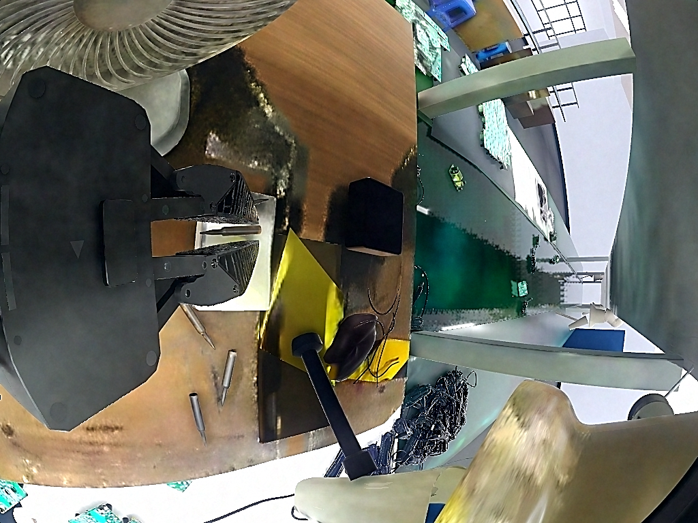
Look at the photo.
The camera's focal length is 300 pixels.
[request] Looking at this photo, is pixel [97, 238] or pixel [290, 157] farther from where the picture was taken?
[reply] pixel [290, 157]
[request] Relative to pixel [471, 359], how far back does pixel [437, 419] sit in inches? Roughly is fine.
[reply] 5
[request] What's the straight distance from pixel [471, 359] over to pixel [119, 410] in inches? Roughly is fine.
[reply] 18
